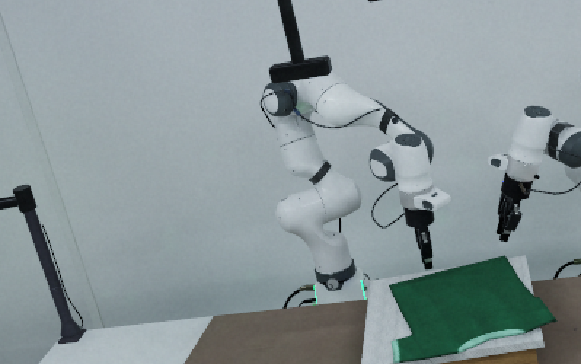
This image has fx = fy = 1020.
When the board at (388, 326) and the spot at (281, 210) are compared by distance to the camera, the closer is the board at (388, 326).
The estimated depth of the spot at (425, 224) from the camera is 2.6m.
In camera coordinates, the spot at (415, 175) has a depth of 2.5m.
The spot at (520, 334) is at a depth of 2.3m.
